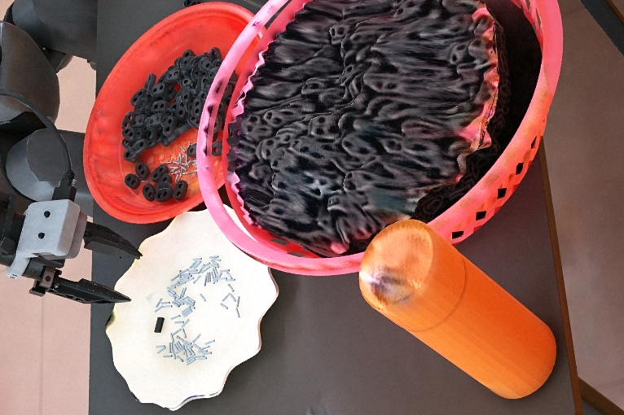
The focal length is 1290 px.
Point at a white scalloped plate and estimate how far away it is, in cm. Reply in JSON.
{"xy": [145, 281], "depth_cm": 123.5}
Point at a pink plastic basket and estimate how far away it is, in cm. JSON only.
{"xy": [292, 264], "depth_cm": 101.5}
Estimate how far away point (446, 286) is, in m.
0.849
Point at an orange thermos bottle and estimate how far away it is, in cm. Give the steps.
Location: (486, 307)
Endpoints: (463, 371), (515, 298)
Span in pixels = sqrt((515 - 463)^2 + (371 - 298)^2) = 90 px
True span: about 6.4 cm
Depth = focal length * true span / span in pixels = 1290 * 6.4 / 90 = 91.7 cm
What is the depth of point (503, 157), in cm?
93.8
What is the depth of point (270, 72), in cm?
114.2
